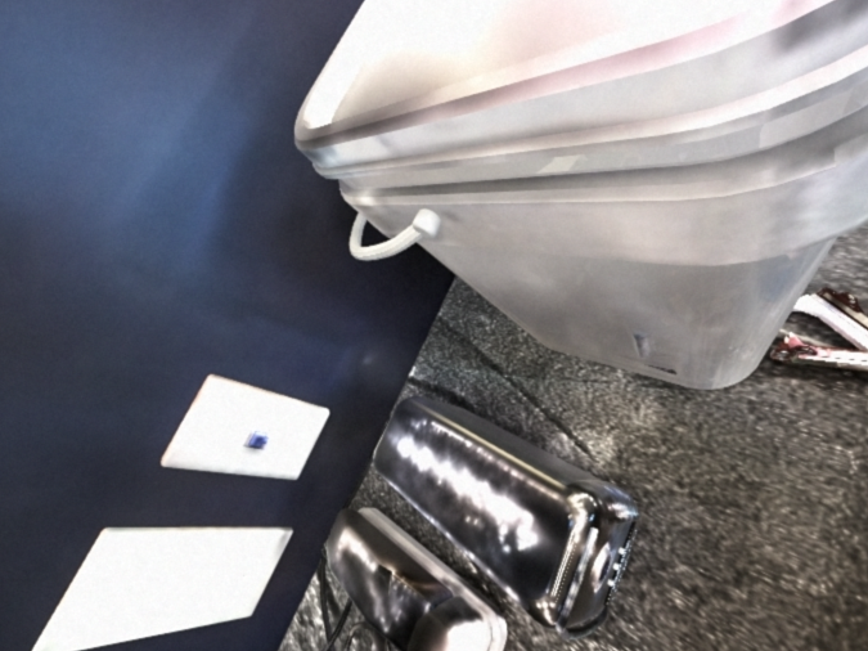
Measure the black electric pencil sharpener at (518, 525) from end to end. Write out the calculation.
True span ≈ 17.4 cm
Endpoints: (374, 453), (621, 578)
Apparent span = √((621 − 374)² + (578 − 453)²) = 277 px
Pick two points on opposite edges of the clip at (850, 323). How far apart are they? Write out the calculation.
True span ≈ 4.1 cm
Endpoints: (846, 368), (853, 294)
Apparent span = √((853 − 846)² + (368 − 294)²) = 74 px
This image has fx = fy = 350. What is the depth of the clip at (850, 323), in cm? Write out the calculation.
Depth = focal length × true span ÷ apparent span = 350 × 4.1 ÷ 74 = 19.4 cm
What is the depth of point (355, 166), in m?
0.133
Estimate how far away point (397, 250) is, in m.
0.147
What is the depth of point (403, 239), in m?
0.140
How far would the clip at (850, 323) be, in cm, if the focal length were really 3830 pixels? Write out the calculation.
Depth = focal length × true span ÷ apparent span = 3830 × 4.1 ÷ 74 = 212.2 cm
